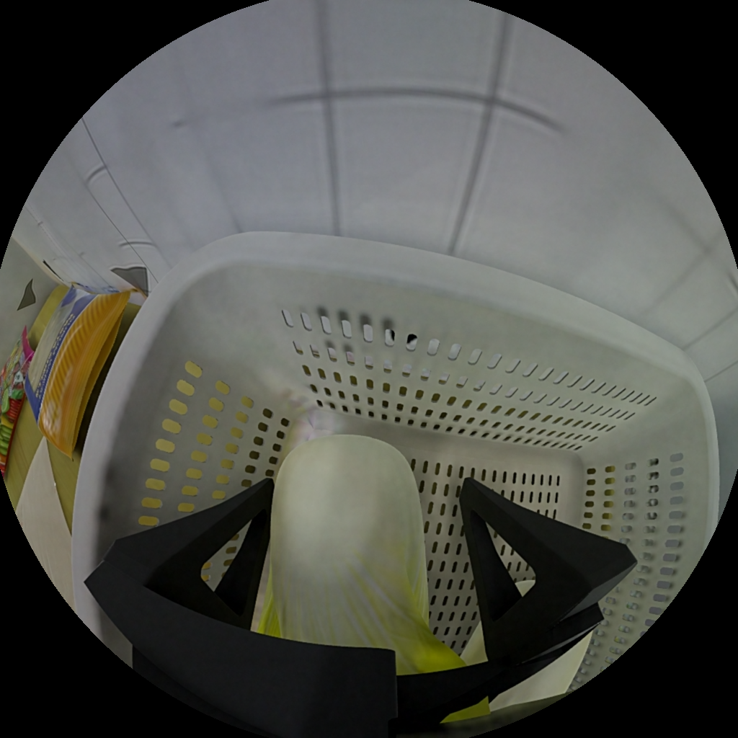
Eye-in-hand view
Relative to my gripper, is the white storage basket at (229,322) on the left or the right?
left
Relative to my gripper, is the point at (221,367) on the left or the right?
left
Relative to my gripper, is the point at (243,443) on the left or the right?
left
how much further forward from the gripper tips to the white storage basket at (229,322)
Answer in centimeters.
approximately 0.7 centimeters
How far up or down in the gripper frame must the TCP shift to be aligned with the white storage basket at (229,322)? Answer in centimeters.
up by 7.3 centimeters
